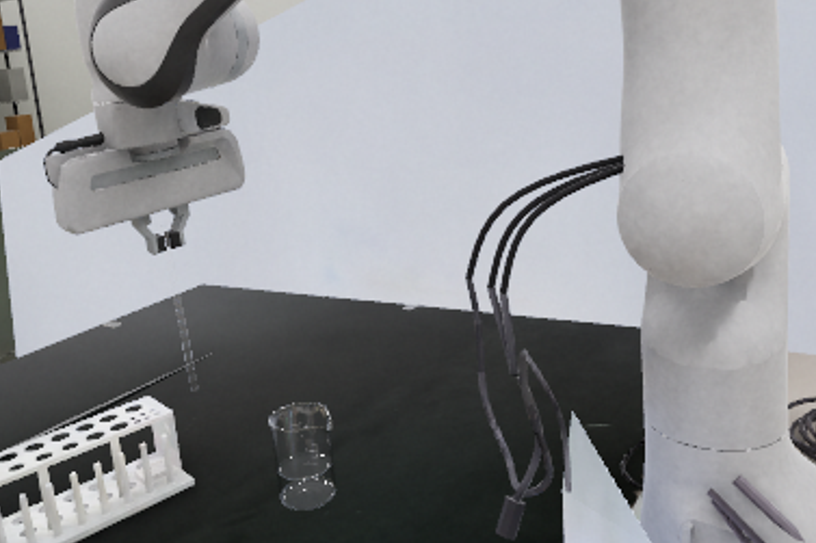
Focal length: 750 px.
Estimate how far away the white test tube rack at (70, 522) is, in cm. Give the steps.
Physical size ≈ 13.0 cm
Edges: (50, 432), (91, 534)
Apparent size = √((91 - 50)² + (534 - 432)²) = 110 px
Depth = focal length · physical size / apparent size = 750 · 13.0 / 110 = 88.6 cm
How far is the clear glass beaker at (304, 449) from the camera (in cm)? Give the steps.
Physical size ≈ 11.6 cm
Edges: (297, 402), (313, 507)
Apparent size = √((313 - 297)² + (507 - 402)²) = 106 px
Depth = focal length · physical size / apparent size = 750 · 11.6 / 106 = 82.1 cm
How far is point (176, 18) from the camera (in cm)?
61.2
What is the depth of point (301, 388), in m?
1.157
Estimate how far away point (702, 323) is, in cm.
58.1
